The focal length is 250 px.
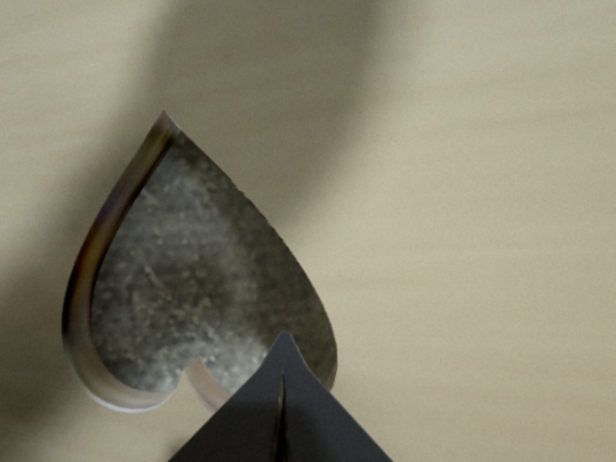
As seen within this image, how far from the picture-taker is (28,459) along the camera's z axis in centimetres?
11.8

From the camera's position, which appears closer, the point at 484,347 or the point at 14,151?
the point at 484,347

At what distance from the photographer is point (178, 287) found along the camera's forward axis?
15.4 cm

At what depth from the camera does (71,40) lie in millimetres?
110

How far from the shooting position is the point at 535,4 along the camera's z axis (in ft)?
0.27

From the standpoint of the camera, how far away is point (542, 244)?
8.2cm

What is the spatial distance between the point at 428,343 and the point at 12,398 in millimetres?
213

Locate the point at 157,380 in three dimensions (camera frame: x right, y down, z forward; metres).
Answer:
(-0.099, 0.098, 0.150)

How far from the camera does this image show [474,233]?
0.09 m

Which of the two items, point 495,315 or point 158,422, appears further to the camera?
point 158,422

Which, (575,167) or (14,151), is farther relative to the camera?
(14,151)

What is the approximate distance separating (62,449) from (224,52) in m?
0.21

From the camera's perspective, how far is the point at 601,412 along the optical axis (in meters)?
0.08

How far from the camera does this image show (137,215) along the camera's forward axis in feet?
0.49

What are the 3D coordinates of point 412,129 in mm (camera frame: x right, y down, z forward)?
(34, -33, 88)

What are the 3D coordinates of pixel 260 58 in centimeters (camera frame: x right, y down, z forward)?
(-1.9, -6.3, 9.7)

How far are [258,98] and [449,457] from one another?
148 mm

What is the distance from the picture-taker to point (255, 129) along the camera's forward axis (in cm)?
9.7

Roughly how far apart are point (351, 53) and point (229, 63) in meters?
0.05

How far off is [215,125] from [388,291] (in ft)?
0.30

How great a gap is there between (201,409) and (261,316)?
0.222ft
